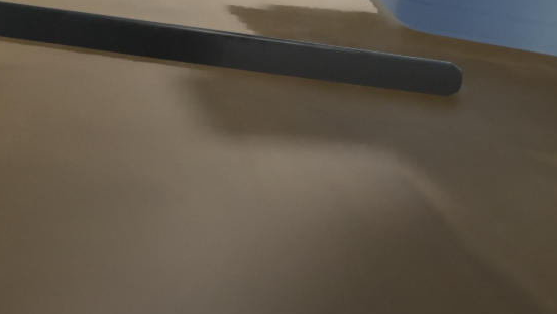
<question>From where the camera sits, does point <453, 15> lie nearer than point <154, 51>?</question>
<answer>Nope.</answer>
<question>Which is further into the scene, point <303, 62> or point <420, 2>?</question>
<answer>Point <420, 2>.</answer>
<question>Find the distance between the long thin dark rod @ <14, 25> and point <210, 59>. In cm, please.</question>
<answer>3.6 centimetres.</answer>
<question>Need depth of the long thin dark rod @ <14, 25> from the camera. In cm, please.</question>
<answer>13.8 centimetres.</answer>
